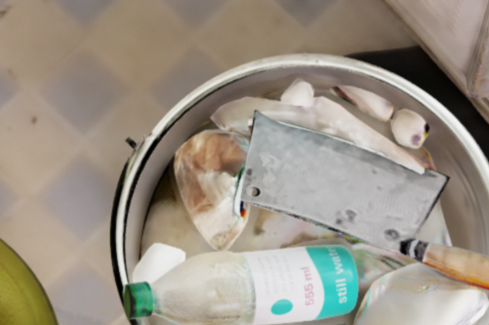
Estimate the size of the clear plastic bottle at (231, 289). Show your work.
Physical size ≈ 17.4 cm
Opposite edges: (152, 295), (357, 282)
Size in pixels = √((357 - 152)² + (295 - 282)²) = 205 px
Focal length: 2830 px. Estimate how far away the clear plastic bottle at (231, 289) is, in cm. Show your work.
Distance = focal length · physical size / size in pixels = 2830 · 17.4 / 205 = 240.2 cm
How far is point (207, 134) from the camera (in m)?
2.436
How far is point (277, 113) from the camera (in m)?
2.423
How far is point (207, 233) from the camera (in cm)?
238.4
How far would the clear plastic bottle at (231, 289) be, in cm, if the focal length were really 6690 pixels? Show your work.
Distance = focal length · physical size / size in pixels = 6690 · 17.4 / 205 = 567.8 cm
